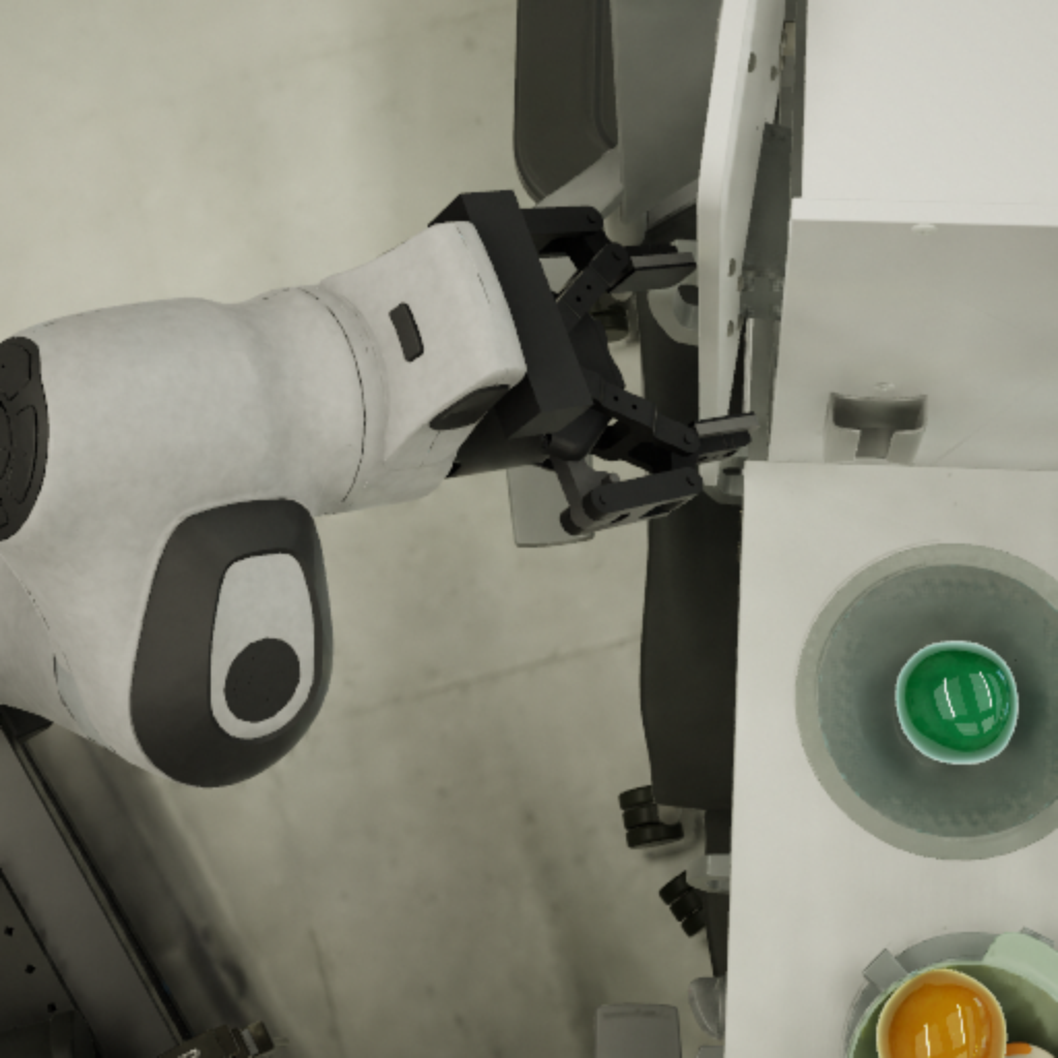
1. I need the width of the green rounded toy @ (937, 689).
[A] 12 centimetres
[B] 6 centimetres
[B]
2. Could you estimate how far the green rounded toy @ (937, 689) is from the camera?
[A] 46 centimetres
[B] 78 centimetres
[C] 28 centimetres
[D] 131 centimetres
[D]
